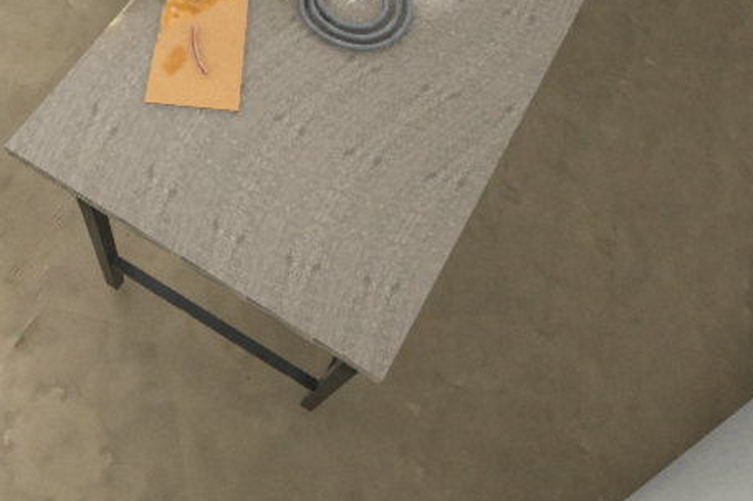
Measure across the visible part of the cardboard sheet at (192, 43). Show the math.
Real span ≈ 18.4 cm
Endpoints: (155, 40), (243, 49)
Span in the image = √((243 - 155)² + (49 - 40)²) = 88 px
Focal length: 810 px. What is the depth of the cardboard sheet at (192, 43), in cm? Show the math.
Depth = focal length × real span / span in the image = 810 × 18.4 / 88 = 169.4 cm
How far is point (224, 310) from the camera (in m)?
2.447
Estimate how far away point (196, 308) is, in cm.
216.2
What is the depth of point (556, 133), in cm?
286.7
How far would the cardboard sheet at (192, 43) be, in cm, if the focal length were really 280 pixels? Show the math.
Depth = focal length × real span / span in the image = 280 × 18.4 / 88 = 58.5 cm
